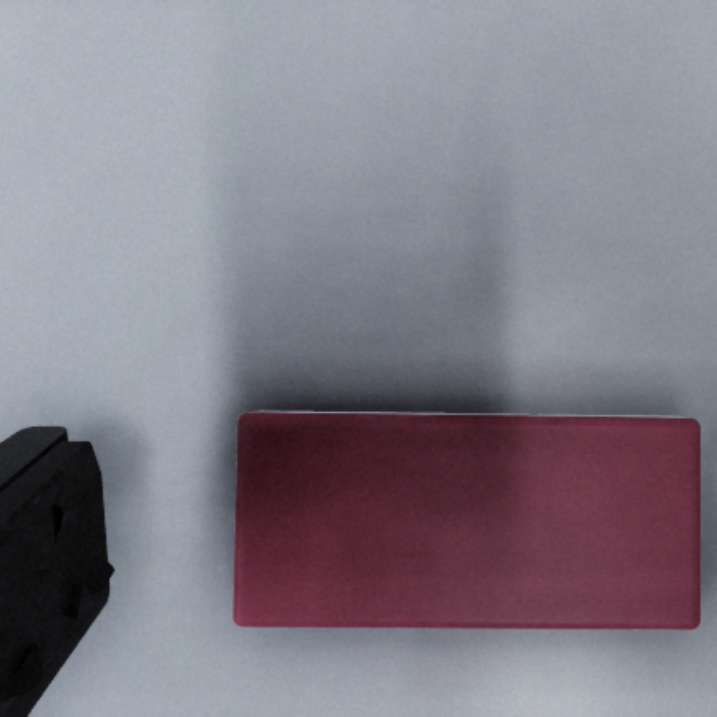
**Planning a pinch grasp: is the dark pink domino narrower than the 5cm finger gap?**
Yes

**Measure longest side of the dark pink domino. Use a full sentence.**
Based on the photo, the length of the dark pink domino is estimated at 4.2cm.

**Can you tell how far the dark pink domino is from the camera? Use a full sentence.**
The camera sees the dark pink domino at a depth of 7.4cm.

